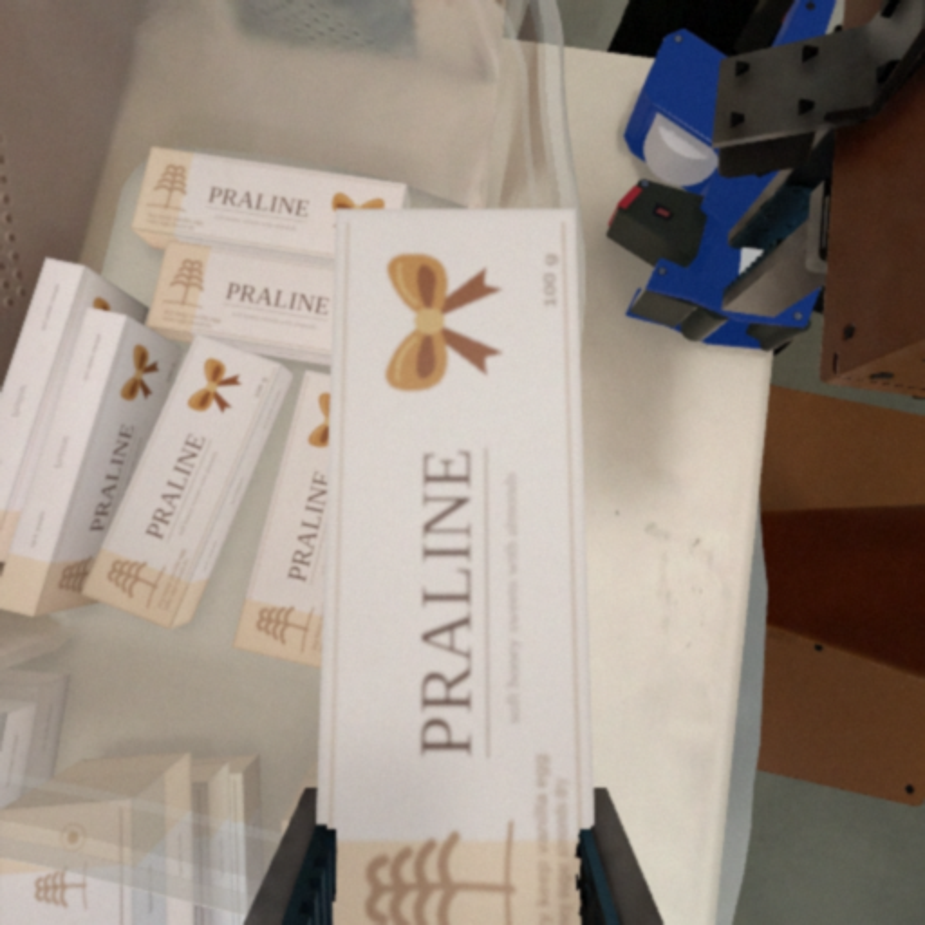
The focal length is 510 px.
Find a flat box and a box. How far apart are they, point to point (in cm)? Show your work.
Flat box: at (201, 454), depth ~ 27.7 cm
Box: at (203, 194), depth ~ 29.5 cm
Difference across the image ~ 15.0 cm
Depth difference = 29.5 - 27.7 = 1.8 cm
Straight-line distance = sqrt(difference across the image**2 + depth difference**2) = sqrt(15.0**2 + 1.8**2) = 15.1 cm
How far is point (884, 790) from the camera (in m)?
0.721
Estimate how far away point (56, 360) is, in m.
0.254
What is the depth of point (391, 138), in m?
0.293
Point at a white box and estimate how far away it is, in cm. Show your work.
Pixel: (477, 672)
Edges: (325, 567), (587, 567)
Size in pixels = 587 - 325 = 262 px
Real size ~ 5.2 cm
Depth = focal length * real size / size in pixels = 510 * 5.2 / 262 = 10.1 cm
